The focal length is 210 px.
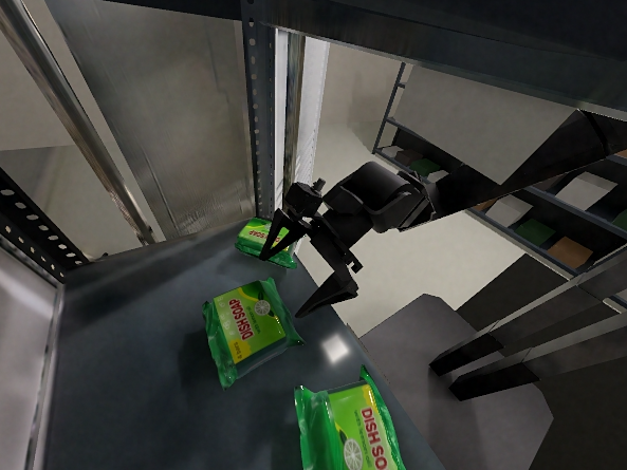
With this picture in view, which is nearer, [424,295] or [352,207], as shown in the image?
[352,207]

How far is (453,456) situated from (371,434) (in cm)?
80.9

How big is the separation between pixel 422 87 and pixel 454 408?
3.551 ft

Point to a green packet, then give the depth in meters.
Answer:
(250, 320), 0.286 meters

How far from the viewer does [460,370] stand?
2.952 ft

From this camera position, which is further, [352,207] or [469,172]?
[469,172]

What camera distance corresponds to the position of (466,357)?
0.738 m

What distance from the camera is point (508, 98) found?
0.411ft

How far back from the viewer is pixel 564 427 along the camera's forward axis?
39.56 inches

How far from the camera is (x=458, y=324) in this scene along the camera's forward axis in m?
1.049

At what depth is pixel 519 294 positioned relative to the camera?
1.546 m

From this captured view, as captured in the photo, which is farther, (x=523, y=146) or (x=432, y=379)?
(x=432, y=379)

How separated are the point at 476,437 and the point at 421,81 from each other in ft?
3.665

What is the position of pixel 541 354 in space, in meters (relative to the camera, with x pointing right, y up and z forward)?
(0.590, -0.312, 0.565)

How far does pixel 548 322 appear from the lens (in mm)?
529

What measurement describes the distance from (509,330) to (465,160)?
27.78 inches

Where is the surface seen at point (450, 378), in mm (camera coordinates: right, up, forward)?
(550, -584, 871)

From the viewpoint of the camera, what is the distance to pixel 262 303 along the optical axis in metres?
0.305
